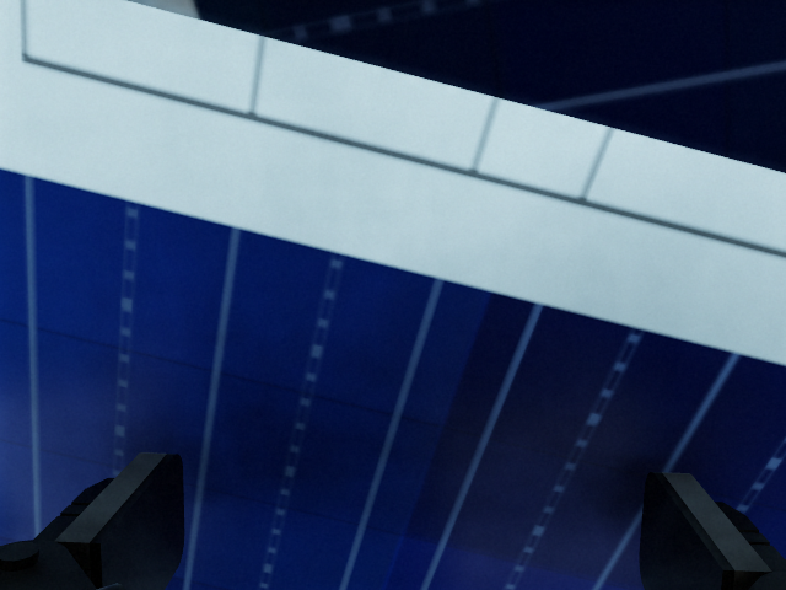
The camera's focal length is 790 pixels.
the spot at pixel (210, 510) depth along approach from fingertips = 1.4 cm
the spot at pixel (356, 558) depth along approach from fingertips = 1.7 cm
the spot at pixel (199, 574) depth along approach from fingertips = 2.2 cm
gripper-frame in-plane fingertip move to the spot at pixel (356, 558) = 1.2 cm to the left; 2.2 cm down
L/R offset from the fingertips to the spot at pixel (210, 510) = 4.3 cm to the left
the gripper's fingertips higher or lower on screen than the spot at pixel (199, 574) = higher
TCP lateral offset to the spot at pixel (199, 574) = 4.9 cm to the left
